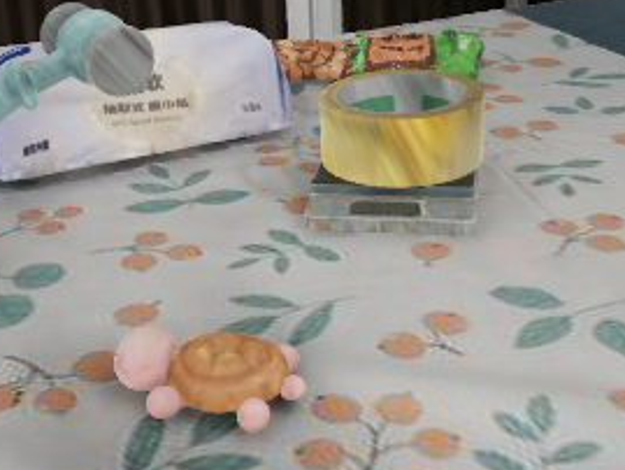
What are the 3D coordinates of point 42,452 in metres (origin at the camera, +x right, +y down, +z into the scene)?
(-0.112, 0.091, 0.424)

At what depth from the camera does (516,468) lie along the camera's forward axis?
407mm

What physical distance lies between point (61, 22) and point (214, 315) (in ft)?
0.555

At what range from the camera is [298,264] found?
57.1 centimetres

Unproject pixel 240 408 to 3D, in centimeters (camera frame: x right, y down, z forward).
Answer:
(-3.0, 7.2, 43.0)

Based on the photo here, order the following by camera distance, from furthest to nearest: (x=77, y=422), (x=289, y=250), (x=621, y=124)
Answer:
(x=621, y=124)
(x=289, y=250)
(x=77, y=422)

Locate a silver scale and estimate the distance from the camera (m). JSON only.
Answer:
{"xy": [384, 212], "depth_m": 0.600}

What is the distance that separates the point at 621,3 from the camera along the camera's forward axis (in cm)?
106.6

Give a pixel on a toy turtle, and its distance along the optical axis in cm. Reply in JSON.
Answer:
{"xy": [235, 366], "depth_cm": 43.8}

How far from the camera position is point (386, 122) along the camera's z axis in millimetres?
594

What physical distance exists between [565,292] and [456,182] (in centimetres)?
11.1

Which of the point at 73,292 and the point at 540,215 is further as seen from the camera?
the point at 540,215

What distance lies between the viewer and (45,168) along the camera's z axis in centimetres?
68.3

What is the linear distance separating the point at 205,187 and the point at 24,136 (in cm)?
12.8

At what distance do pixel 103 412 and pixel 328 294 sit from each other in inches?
5.61

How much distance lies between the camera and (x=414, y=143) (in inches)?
23.54

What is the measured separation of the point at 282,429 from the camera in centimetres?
43.4

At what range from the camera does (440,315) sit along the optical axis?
0.514m

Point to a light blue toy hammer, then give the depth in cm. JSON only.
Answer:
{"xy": [84, 52], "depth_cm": 48.4}
